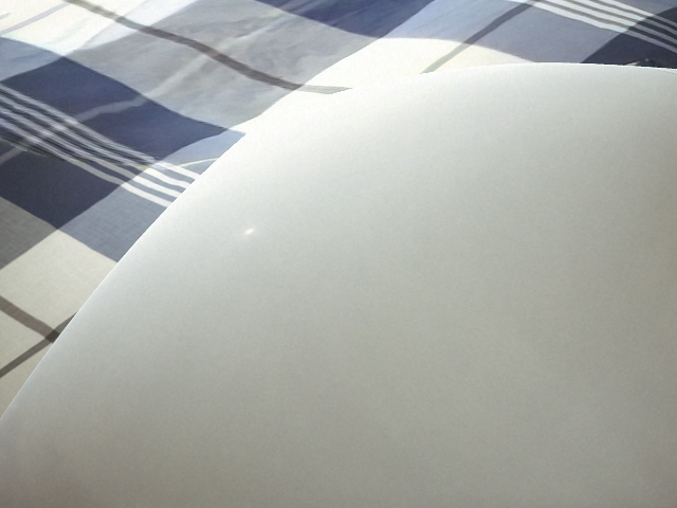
Tell me if point (x=513, y=10) is farther away than point (x=381, y=496). (yes/no) Answer: yes
What's the depth to point (x=150, y=351), in centimeters? Answer: 107.4 cm
Give the 3D distance separating point (x=36, y=304) and point (x=566, y=336). Give it in centimeters. Answer: 34.7 cm
I'd like the distance from the camera to point (x=523, y=428). Give it in centimeters. Answer: 99.8 cm
